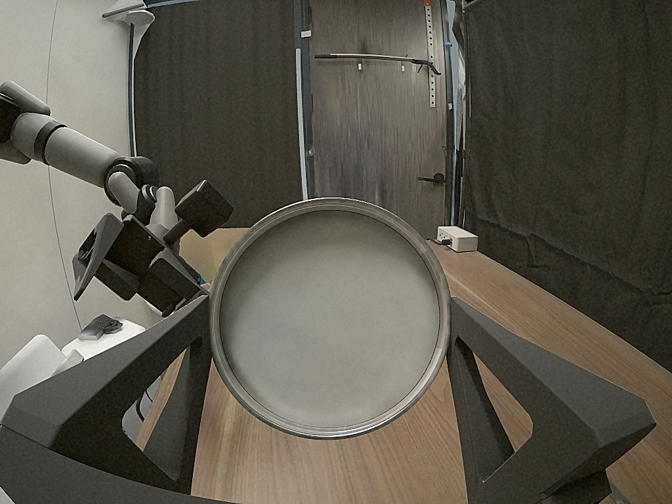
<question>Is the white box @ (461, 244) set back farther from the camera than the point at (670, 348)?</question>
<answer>Yes.</answer>
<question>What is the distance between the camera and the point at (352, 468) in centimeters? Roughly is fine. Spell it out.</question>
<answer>Twenty-seven centimetres.</answer>
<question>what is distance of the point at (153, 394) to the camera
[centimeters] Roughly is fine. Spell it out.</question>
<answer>One hundred six centimetres.</answer>
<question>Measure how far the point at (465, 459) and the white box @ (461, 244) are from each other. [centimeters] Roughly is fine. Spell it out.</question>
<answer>Eighty-seven centimetres.</answer>
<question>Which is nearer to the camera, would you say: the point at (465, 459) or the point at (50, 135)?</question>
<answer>The point at (465, 459).</answer>
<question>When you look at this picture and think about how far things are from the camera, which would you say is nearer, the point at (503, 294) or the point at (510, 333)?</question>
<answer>The point at (510, 333).</answer>
